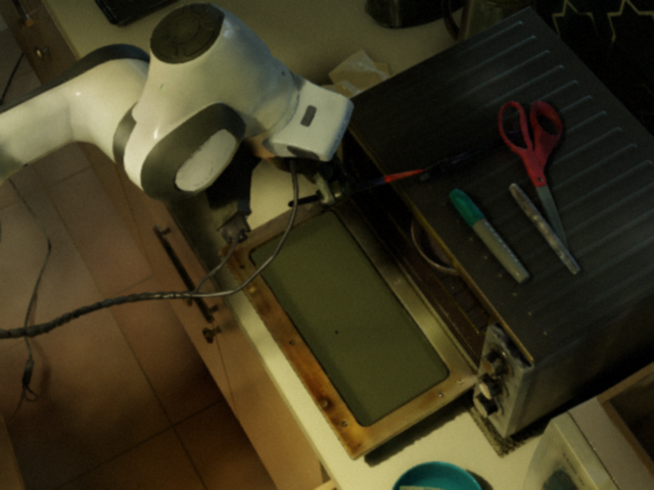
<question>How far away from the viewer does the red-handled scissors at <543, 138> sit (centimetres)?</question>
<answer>136</answer>
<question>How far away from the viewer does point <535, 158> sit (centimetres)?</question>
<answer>135</answer>
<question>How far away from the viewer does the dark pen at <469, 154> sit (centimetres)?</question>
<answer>137</answer>
